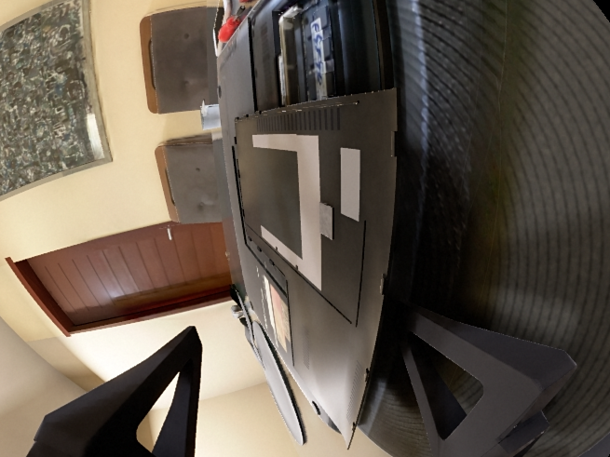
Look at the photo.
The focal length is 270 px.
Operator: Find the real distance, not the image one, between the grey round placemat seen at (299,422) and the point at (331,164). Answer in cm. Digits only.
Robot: 56.4
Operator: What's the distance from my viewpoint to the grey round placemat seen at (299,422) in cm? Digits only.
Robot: 46.0
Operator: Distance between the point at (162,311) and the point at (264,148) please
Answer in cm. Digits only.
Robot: 186.7
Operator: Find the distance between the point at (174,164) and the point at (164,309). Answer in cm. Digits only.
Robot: 113.2
